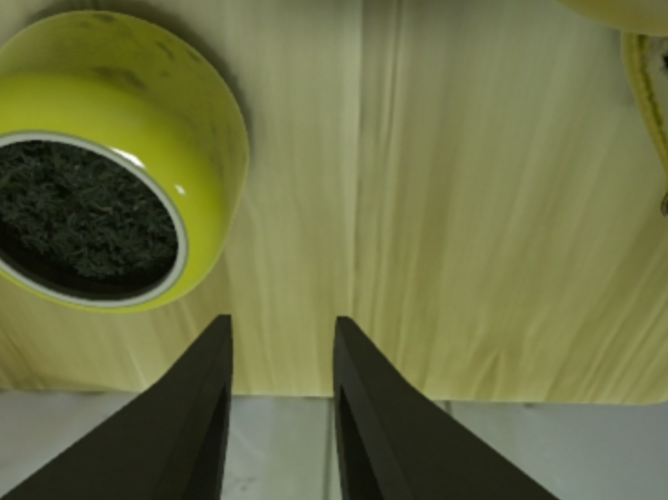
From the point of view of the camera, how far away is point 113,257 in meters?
0.242

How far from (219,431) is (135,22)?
186 mm

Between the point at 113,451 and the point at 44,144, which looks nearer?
the point at 113,451

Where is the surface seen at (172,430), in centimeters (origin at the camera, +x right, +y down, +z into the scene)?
(-2.1, 2.3, 6.6)

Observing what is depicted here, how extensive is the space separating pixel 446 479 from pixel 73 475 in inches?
1.62

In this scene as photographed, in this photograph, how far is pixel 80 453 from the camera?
5.9 cm

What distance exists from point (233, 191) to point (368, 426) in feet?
0.562

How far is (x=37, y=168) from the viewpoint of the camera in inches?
8.26

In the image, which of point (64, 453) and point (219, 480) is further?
point (219, 480)

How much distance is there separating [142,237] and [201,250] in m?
0.034

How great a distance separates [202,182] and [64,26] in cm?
8.6

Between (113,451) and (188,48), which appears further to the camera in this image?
(188,48)

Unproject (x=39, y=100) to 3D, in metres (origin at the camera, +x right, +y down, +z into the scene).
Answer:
(-0.104, -0.053, 0.175)

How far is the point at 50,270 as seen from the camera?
0.257 meters

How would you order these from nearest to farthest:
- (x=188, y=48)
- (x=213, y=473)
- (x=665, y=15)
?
1. (x=213, y=473)
2. (x=665, y=15)
3. (x=188, y=48)

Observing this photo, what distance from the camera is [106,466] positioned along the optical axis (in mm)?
58

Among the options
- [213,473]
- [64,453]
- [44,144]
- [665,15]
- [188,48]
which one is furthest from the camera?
[188,48]

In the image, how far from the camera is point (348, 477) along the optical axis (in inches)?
3.91

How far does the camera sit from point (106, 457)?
0.059m

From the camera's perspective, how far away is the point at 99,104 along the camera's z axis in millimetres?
180

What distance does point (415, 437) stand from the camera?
69 mm

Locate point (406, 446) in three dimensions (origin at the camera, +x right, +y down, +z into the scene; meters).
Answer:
(0.009, 0.024, 0.066)

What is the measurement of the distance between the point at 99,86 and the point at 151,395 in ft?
0.480
